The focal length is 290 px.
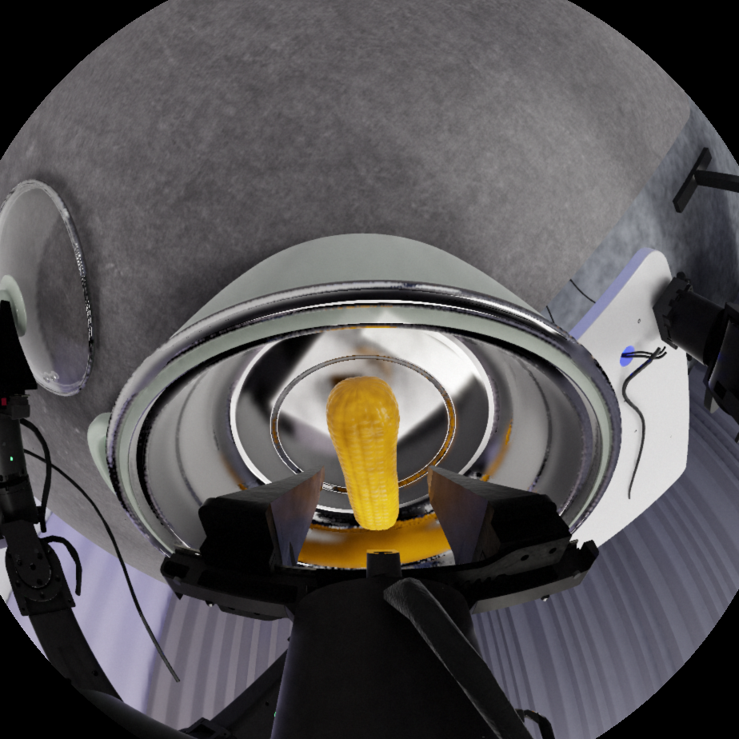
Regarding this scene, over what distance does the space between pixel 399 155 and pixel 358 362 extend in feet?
0.430

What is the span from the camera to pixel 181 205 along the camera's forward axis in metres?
0.151

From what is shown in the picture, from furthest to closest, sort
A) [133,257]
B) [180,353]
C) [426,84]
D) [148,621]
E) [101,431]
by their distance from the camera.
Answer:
[148,621]
[133,257]
[426,84]
[101,431]
[180,353]

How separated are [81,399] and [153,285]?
0.645ft

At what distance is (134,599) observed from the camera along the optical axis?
151 mm

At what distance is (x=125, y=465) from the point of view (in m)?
0.078

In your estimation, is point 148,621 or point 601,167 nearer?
point 601,167

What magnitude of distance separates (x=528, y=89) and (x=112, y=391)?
0.441 m

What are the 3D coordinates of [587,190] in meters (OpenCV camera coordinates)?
(0.166, -0.138, 0.152)

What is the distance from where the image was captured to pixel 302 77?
0.116 m

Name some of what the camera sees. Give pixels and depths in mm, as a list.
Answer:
- yellow corn (376,405): 136 mm
- clear glass lid (49,311): 140 mm

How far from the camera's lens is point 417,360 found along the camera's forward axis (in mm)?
159

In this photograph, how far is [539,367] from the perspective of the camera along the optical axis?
0.076 metres

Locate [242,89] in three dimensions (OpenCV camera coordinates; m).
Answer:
(-0.081, -0.181, 0.115)

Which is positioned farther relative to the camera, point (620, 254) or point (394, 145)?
point (620, 254)

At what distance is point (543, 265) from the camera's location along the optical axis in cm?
18.3

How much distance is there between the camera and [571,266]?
0.600 feet

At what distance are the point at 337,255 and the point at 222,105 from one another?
0.549 ft
